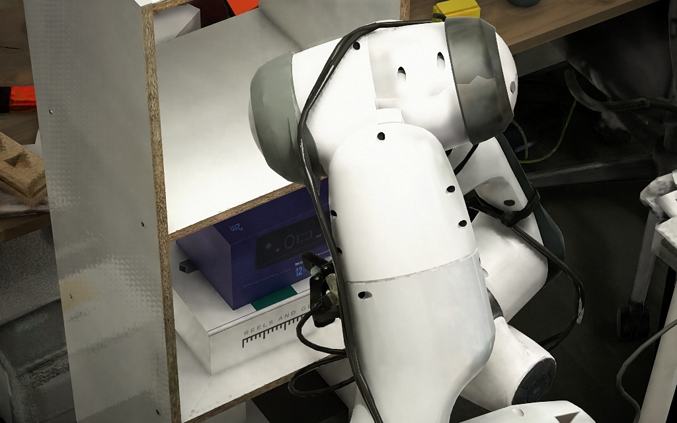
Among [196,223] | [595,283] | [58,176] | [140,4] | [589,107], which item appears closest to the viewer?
[140,4]

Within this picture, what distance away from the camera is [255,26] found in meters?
2.278

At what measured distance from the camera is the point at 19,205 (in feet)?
8.507

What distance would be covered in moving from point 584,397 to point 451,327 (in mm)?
1907

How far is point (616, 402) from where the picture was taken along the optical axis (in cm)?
330.8

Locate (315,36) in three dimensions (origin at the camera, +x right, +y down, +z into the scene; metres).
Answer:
(-0.027, -0.202, 2.201)

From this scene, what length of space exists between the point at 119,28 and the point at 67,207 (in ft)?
1.396

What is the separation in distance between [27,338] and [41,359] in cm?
4.7

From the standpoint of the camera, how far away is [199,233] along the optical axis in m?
2.245

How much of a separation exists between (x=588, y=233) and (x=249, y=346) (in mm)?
1473

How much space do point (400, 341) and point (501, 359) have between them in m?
0.437

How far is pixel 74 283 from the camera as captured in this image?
2.339 m

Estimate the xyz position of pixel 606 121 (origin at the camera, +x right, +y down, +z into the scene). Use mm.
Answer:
(532, -179, 3795)

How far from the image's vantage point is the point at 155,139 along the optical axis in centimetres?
191.5

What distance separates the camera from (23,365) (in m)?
3.067

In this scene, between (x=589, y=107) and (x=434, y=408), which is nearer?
(x=434, y=408)

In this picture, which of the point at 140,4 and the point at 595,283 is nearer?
the point at 140,4

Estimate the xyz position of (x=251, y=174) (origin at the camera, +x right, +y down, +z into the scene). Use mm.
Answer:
(-94, -40, 2080)

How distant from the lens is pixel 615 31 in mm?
3227

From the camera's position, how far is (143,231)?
2.039 meters

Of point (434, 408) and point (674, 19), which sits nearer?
point (434, 408)

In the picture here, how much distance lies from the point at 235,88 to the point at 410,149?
768mm

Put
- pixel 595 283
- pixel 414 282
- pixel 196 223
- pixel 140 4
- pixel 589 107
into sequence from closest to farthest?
pixel 414 282 < pixel 140 4 < pixel 196 223 < pixel 589 107 < pixel 595 283
